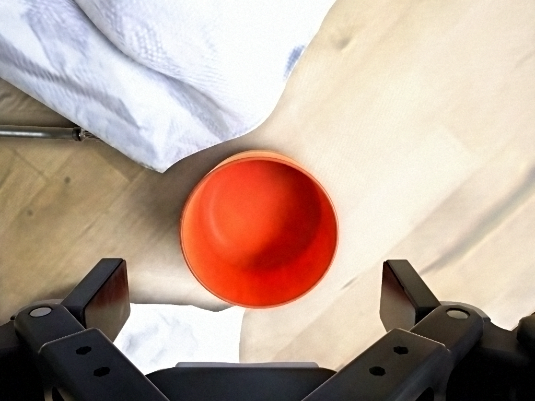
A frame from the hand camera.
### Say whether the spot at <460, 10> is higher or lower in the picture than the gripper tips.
higher

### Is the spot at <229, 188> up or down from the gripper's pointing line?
up

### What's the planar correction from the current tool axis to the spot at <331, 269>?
41 mm to the right / 39 mm down

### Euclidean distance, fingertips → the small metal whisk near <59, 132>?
about 140 mm

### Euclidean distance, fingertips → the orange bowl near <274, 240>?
about 94 mm

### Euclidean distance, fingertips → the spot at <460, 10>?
about 175 mm

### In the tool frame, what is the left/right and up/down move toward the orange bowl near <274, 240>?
8 mm to the right / 19 mm down

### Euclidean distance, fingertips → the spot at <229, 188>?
about 93 mm

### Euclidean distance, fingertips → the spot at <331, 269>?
about 114 mm

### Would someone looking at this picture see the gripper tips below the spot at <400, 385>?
no

